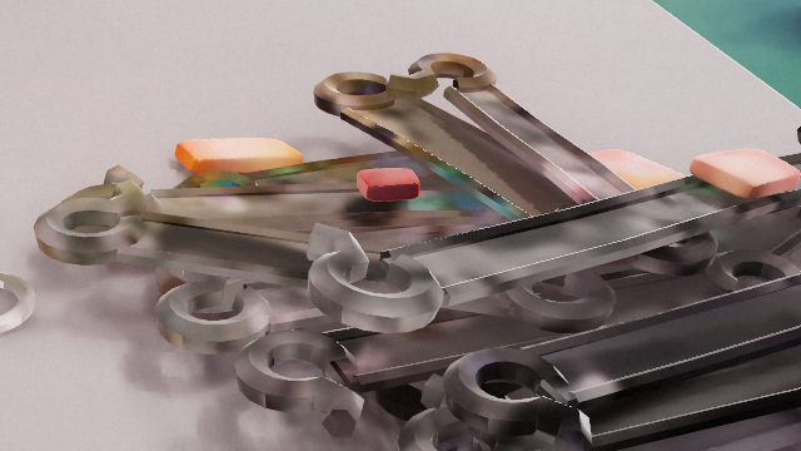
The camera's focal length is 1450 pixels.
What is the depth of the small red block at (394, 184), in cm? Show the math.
Actual span ≈ 1.3 cm
Endpoints: (357, 184), (420, 184)
Span in the image = 420 − 357 = 63 px
Distance = focal length × actual span / span in the image = 1450 × 1.3 / 63 = 29.9 cm
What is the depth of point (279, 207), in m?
0.29
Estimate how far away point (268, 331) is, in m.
0.26
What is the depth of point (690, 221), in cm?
25.8
